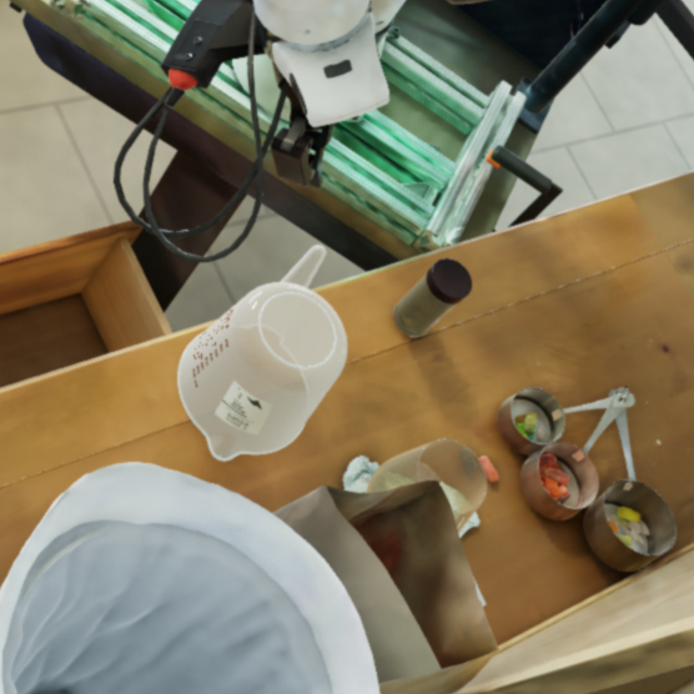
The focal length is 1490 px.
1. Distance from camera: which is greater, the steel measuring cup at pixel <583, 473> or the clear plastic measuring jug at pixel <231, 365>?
The steel measuring cup
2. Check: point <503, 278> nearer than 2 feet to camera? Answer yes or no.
No
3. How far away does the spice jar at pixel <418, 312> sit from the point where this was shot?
~4.7 feet
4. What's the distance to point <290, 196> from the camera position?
~5.5 feet
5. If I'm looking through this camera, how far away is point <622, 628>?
~3.5 feet
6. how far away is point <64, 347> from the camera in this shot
~6.0 feet
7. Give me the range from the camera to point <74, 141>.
~8.1 feet
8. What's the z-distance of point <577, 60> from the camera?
~5.7 feet
